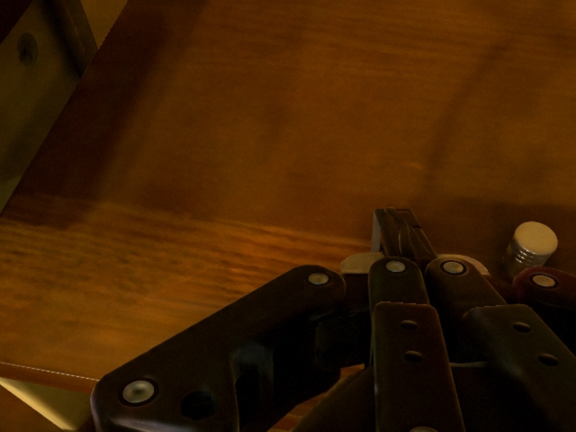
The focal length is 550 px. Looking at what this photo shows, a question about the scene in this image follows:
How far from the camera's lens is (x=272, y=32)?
246 mm

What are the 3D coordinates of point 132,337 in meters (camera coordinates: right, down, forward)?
(-0.046, 0.036, 0.163)

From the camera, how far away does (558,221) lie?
0.18m

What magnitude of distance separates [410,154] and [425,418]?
0.452 feet

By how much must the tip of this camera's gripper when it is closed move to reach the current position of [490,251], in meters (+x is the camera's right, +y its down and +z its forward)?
(0.033, 0.005, 0.004)

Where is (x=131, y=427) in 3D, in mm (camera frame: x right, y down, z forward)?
(-23, 32, 83)

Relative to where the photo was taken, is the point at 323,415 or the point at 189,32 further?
the point at 189,32

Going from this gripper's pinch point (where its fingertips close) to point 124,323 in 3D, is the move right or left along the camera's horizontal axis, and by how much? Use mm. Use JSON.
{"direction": "left", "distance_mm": 81}

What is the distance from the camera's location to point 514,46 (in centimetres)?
23.6

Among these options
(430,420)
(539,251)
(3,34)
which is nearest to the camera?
(430,420)

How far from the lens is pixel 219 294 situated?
0.559 feet

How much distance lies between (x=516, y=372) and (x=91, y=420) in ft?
1.07

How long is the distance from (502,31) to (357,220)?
0.403ft

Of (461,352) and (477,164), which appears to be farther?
(477,164)

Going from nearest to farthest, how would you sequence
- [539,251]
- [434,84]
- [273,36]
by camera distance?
[539,251]
[434,84]
[273,36]

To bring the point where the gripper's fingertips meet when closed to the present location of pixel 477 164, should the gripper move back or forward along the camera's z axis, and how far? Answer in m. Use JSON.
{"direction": "forward", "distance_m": 0.026}

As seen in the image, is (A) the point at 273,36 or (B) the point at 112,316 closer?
(B) the point at 112,316

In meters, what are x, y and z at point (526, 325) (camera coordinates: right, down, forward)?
(0.042, 0.019, 0.097)

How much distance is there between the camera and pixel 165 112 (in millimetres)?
218

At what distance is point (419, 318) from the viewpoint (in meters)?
0.10

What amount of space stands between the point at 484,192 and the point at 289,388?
0.11m

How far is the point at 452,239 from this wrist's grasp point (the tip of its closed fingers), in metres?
0.02

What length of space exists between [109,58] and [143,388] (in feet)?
0.61

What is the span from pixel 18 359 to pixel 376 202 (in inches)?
4.79

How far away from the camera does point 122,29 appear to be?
0.25m

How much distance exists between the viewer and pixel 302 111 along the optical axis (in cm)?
21.7

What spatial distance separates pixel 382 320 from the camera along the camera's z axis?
99 millimetres
